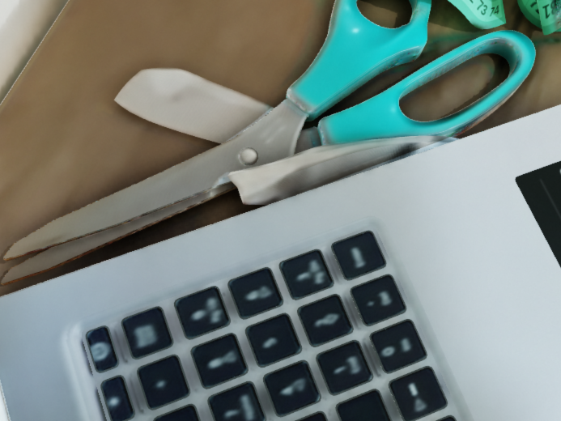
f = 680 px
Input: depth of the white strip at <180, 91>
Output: 25.9 cm.
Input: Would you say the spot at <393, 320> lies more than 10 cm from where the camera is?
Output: Yes.
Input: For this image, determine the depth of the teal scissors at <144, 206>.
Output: 23.7 cm.
